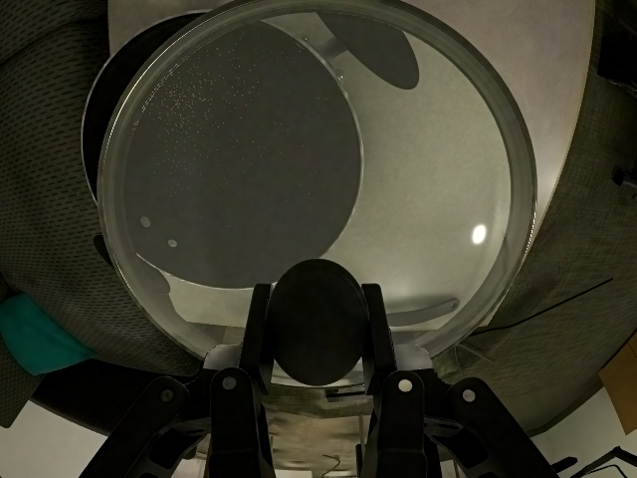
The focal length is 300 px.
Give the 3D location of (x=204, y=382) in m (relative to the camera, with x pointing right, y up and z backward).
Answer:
(-0.034, -0.043, -0.077)

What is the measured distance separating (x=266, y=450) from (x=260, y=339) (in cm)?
3.7

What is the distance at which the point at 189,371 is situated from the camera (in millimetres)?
633

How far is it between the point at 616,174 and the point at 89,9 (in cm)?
152.7

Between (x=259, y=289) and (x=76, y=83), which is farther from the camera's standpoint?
(x=76, y=83)

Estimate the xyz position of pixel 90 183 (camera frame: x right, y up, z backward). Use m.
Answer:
(-0.192, 0.047, -0.195)

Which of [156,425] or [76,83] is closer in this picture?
[156,425]

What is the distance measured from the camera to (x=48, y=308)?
47.1 cm

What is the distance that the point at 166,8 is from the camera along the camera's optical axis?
0.202 meters

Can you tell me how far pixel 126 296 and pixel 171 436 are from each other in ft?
1.590

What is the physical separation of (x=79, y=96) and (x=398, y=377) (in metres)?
0.456

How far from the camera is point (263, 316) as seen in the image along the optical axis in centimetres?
9.5

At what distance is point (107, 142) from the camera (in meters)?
0.106

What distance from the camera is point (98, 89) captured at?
0.155 m

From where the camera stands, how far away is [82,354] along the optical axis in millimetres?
548

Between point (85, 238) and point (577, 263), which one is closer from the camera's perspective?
point (85, 238)

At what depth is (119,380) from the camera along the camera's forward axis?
0.622 m

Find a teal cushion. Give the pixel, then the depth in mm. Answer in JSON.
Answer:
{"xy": [23, 321], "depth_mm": 441}
